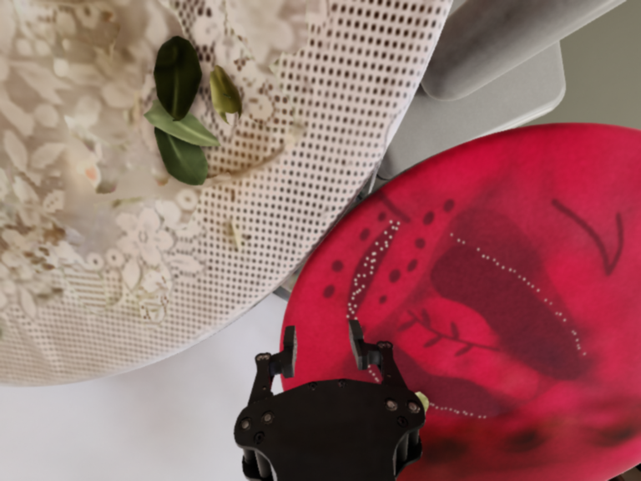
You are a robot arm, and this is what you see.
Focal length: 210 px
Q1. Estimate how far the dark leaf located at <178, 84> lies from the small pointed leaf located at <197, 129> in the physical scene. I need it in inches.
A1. around 1.3 in

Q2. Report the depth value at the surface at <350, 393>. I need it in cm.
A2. around 10.9 cm

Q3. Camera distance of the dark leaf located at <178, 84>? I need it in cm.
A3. around 17.3 cm

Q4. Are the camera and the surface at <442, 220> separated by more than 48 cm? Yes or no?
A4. no

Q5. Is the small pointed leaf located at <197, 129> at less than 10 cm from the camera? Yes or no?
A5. no

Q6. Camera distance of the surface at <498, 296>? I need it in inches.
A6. around 8.8 in

